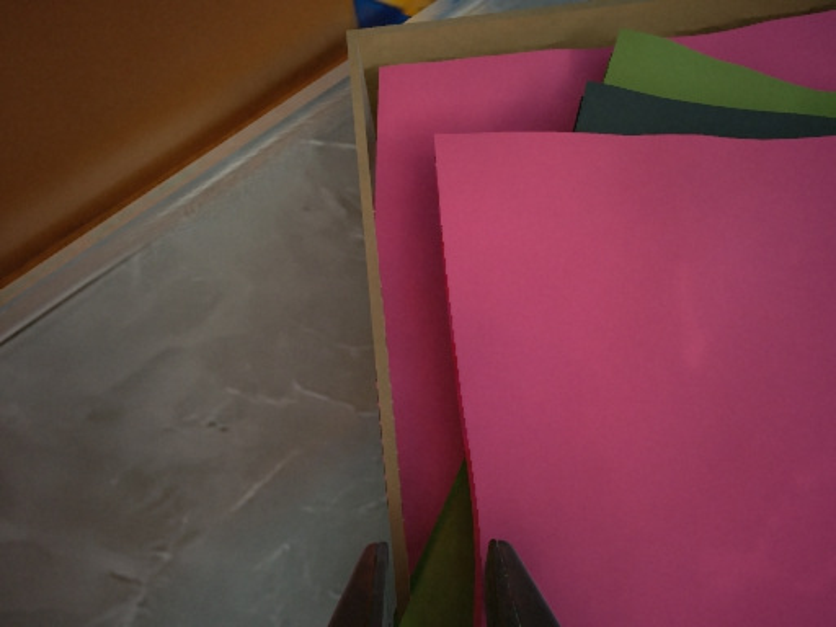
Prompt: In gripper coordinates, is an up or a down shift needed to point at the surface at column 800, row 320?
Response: up

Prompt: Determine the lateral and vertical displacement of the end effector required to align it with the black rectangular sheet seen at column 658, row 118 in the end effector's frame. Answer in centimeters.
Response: 5.4 to the right, 6.8 up

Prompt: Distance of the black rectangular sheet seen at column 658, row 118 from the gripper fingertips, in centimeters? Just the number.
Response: 11.3

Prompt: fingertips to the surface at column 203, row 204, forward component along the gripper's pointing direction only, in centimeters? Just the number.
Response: 14.7

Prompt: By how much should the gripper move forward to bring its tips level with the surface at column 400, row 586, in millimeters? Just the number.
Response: 13

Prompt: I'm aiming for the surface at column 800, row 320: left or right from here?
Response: right

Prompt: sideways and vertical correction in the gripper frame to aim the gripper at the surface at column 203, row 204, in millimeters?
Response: 91 to the left, 26 up

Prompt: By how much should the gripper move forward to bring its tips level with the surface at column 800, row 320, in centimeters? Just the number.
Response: 3.6

